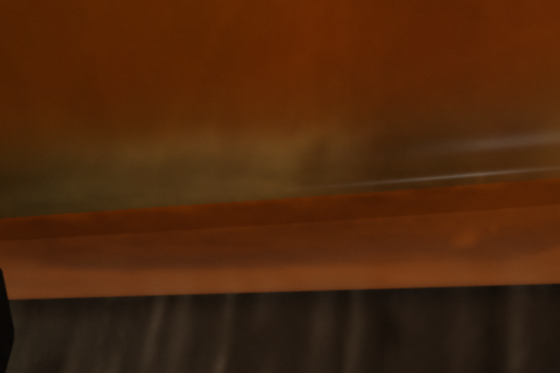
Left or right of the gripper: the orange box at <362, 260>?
Right, as far as I can tell.

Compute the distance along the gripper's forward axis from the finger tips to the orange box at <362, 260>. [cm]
The orange box at <362, 260> is 7.5 cm ahead.

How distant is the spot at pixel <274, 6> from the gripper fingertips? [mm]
Looks like 85 mm.

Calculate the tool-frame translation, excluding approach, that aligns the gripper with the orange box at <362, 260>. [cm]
Move the gripper 1.2 cm right and 5.0 cm down.

